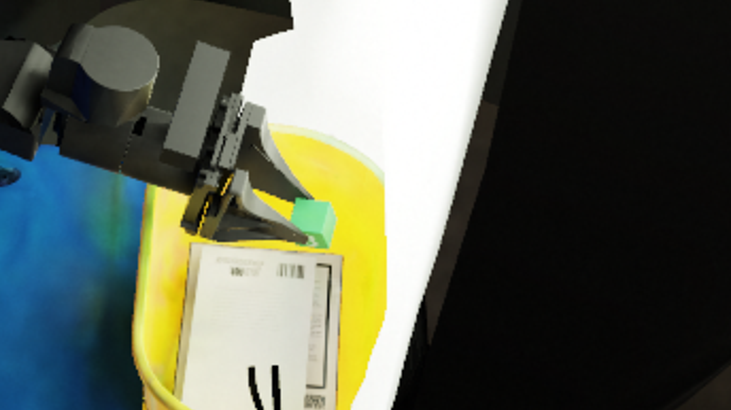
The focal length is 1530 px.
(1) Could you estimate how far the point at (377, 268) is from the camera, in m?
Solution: 1.35 meters
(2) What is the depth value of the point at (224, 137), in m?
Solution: 1.16 meters
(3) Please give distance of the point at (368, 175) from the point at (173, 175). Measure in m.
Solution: 0.21 meters
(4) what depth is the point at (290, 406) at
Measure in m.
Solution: 1.26 meters
